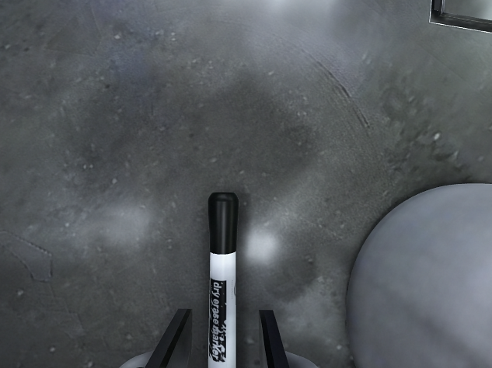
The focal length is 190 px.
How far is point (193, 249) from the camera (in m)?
0.122
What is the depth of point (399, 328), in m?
0.088
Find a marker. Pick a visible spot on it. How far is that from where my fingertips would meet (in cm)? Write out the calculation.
Where the fingertips would meet: pixel (225, 327), depth ~ 9.9 cm
Marker: pixel (226, 276), depth ~ 10.5 cm
Ahead = object depth - fingertip depth = 10.5 - 9.9 = 0.6 cm
Right of the fingertips ~ 0.0 cm
Down from the fingertips ~ -2.4 cm
Straight-line distance = sqrt(ahead**2 + right**2 + down**2) = sqrt(0.6**2 + 0.0**2 + (-2.4)**2) = 2.5 cm
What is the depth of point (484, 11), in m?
0.138
